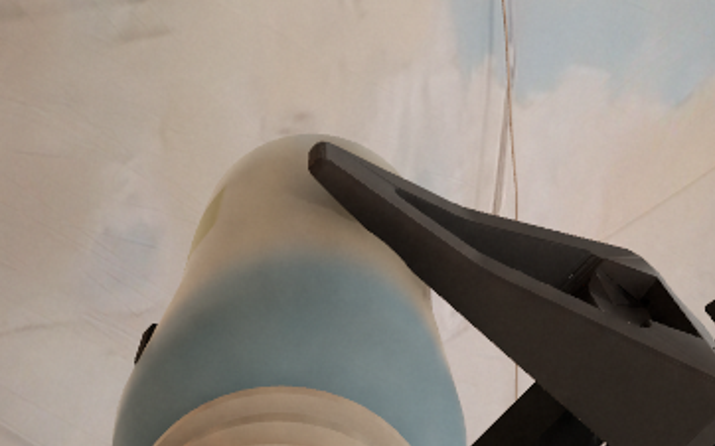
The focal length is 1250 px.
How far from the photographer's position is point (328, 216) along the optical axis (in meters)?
0.20

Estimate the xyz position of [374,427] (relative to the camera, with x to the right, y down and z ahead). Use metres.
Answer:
(0.002, 0.024, 0.149)

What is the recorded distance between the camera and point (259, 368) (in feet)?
0.50

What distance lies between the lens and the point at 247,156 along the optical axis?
252 millimetres

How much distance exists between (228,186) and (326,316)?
8.2 centimetres

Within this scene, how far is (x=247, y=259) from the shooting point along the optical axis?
18.2cm

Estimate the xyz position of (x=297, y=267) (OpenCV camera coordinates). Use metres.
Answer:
(-0.008, 0.006, 0.175)

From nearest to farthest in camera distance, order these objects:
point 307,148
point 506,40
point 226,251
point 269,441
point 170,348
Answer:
point 269,441, point 170,348, point 226,251, point 307,148, point 506,40

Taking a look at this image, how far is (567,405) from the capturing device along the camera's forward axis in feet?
0.65

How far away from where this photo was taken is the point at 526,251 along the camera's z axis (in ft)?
0.77

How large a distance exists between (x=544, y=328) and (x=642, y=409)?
2.0 centimetres

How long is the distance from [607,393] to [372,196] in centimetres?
4.9

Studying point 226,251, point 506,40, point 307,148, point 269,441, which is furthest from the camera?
point 506,40

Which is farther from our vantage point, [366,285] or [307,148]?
[307,148]

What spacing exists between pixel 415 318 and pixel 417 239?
0.03m

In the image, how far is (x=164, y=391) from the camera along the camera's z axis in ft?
0.52

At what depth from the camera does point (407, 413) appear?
156mm

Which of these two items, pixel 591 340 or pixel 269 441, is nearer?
pixel 269 441

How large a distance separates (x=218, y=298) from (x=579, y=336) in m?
0.06

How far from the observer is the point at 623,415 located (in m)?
0.20

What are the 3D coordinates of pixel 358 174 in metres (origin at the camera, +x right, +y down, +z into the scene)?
(0.000, -0.008, 0.210)

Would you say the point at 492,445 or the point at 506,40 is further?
the point at 506,40
